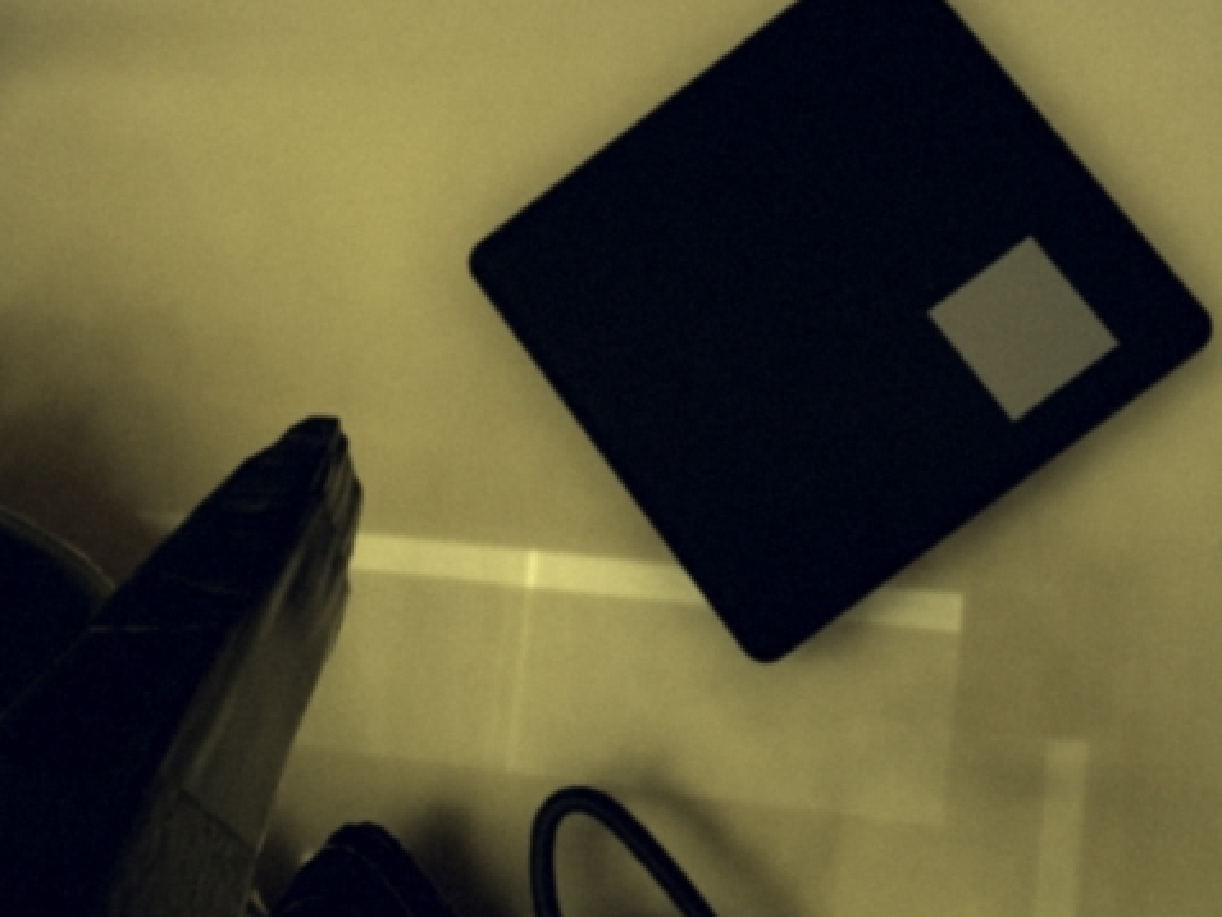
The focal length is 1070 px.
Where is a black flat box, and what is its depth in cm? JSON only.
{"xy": [864, 339], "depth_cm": 18.7}
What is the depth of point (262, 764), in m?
0.095
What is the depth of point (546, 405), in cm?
20.8
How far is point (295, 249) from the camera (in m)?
0.217
